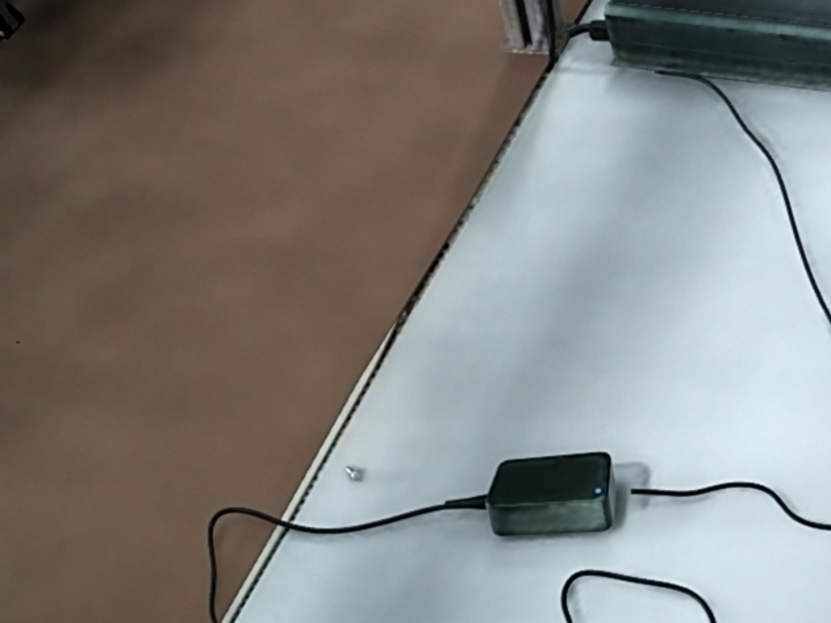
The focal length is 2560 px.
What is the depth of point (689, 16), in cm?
222.2
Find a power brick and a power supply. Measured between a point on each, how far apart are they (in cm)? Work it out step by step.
Power brick: pixel (577, 481), depth ≈ 179.7 cm
Power supply: pixel (693, 5), depth ≈ 223.5 cm
Difference across the image ≈ 37.7 cm
Depth difference = 223.5 - 179.7 = 43.8 cm
Distance = sqrt(difference across the image^2 + depth difference^2) = sqrt(37.7^2 + 43.8^2) = 57.8 cm
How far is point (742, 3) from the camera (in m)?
2.226
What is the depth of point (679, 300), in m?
1.998
